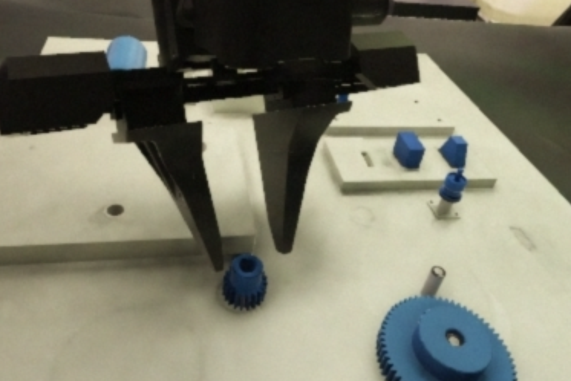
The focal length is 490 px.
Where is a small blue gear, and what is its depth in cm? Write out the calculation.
Pixel: (247, 286)
Opposite edges: (241, 310), (249, 254)
Size in pixels = sqrt((249 - 241)**2 + (310 - 254)**2) = 57 px
Physical size ~ 2.7 cm
Distance from the camera = focal length * physical size / size in pixels = 490 * 2.7 / 57 = 23.2 cm
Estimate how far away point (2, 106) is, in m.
0.168
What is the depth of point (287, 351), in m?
0.227
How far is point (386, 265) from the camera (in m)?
0.279
